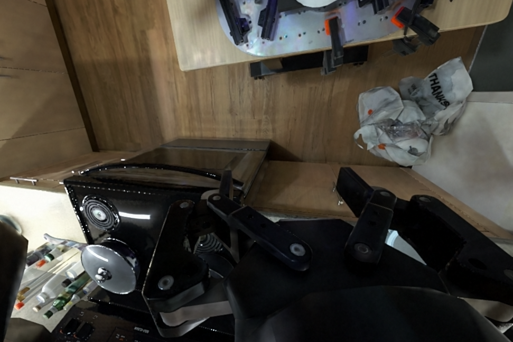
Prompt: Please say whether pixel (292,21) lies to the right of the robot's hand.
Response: Yes

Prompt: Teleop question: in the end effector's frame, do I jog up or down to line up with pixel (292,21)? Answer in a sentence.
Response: To aim directly at pixel (292,21), the end effector must shift, in its own frame, up.

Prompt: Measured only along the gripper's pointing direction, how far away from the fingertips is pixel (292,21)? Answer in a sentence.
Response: The approach-axis offset between the TCP and pixel (292,21) is 0.402 metres.

